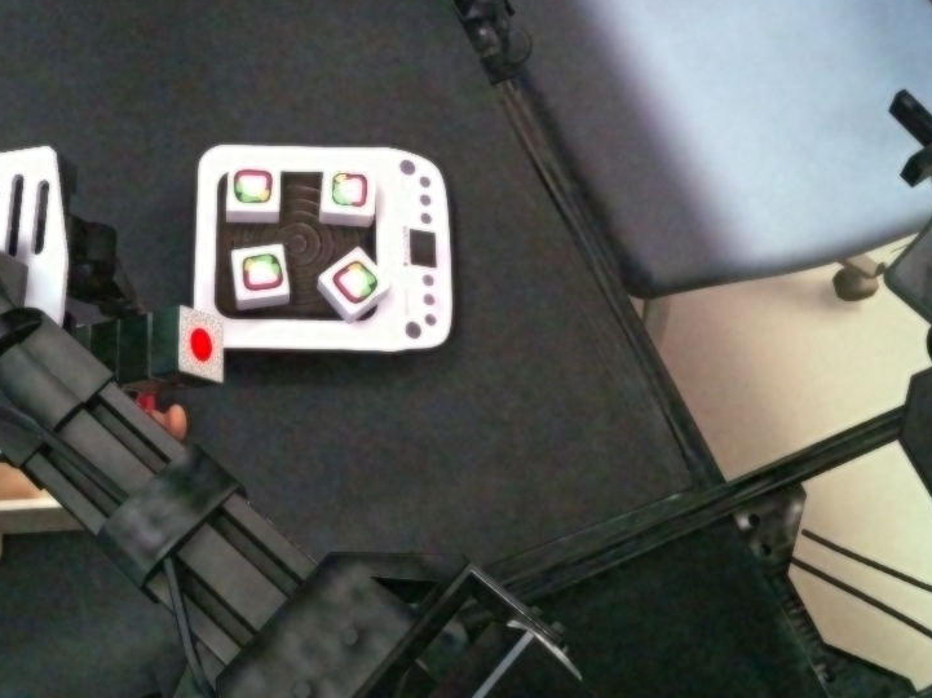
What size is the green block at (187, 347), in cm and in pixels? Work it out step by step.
Actual size ~ 4.5 cm
Endpoints: (187, 307), (187, 386)
Size in the image = 386 - 307 = 79 px
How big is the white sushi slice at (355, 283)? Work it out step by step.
Actual size ~ 4.1 cm
Endpoints: (331, 304), (376, 266)
Size in the image = sqrt((376 - 331)**2 + (304 - 266)**2) = 59 px
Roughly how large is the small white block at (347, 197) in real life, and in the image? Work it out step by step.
Actual size ~ 4.1 cm
Endpoints: (346, 224), (350, 166)
Size in the image = sqrt((350 - 346)**2 + (224 - 166)**2) = 58 px
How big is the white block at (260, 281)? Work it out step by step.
Actual size ~ 4.1 cm
Endpoints: (256, 247), (264, 306)
Size in the image = sqrt((264 - 256)**2 + (306 - 247)**2) = 60 px
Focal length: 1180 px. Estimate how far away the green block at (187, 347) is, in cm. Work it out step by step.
Distance = focal length * actual size / size in the image = 1180 * 4.5 / 79 = 67.2 cm
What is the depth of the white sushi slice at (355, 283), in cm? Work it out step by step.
Distance = focal length * actual size / size in the image = 1180 * 4.1 / 59 = 82.0 cm
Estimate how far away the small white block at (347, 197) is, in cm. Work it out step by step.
Distance = focal length * actual size / size in the image = 1180 * 4.1 / 58 = 83.4 cm
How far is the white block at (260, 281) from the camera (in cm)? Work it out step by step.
Distance = focal length * actual size / size in the image = 1180 * 4.1 / 60 = 80.6 cm
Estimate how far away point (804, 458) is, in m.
0.81
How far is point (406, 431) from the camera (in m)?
0.82
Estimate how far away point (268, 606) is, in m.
0.35
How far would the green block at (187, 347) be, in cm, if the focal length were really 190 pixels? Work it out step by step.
Distance = focal length * actual size / size in the image = 190 * 4.5 / 79 = 10.8 cm
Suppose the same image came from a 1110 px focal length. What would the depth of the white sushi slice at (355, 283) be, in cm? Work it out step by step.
Distance = focal length * actual size / size in the image = 1110 * 4.1 / 59 = 77.1 cm
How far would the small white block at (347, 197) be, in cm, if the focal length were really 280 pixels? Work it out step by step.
Distance = focal length * actual size / size in the image = 280 * 4.1 / 58 = 19.8 cm
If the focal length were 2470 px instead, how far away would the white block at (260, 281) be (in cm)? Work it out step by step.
Distance = focal length * actual size / size in the image = 2470 * 4.1 / 60 = 168.8 cm
